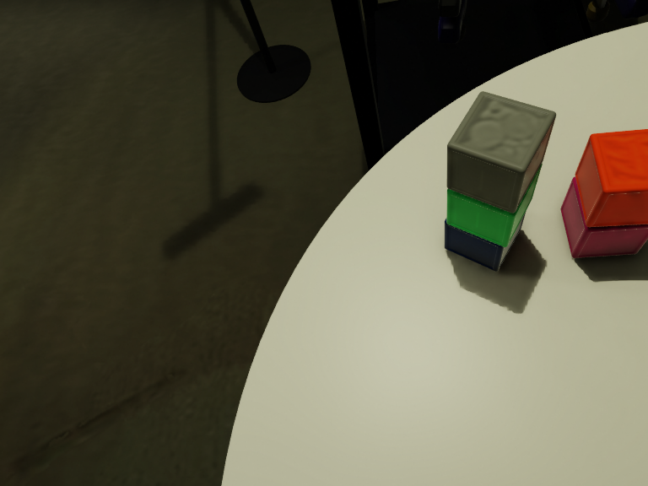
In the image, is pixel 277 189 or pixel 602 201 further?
pixel 277 189

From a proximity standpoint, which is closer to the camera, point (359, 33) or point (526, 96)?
point (526, 96)

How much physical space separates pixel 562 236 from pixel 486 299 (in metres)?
0.09

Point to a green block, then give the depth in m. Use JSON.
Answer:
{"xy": [497, 228], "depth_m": 0.376}

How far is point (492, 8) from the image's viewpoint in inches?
48.98

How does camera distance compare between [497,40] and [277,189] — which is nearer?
[497,40]

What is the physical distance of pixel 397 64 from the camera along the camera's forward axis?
4.015 ft

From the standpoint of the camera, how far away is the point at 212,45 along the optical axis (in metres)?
1.80

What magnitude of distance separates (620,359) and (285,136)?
126.4 cm

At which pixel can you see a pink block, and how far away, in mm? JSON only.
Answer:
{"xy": [575, 221], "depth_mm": 417}

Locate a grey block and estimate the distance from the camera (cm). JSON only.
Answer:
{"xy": [490, 170], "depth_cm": 32.1}

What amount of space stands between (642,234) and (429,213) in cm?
17.7

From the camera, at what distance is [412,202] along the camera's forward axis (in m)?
0.49

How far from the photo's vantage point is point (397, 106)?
1161 millimetres

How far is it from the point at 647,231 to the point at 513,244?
0.10 m

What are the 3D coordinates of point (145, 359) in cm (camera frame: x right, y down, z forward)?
(-46.2, 30.3, 127.2)

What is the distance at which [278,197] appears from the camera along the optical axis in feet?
4.67

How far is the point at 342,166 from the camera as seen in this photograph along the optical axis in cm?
142.6

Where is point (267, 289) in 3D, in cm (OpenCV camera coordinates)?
(-14.8, 12.3, 129.1)

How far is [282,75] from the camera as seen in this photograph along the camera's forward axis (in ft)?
5.37
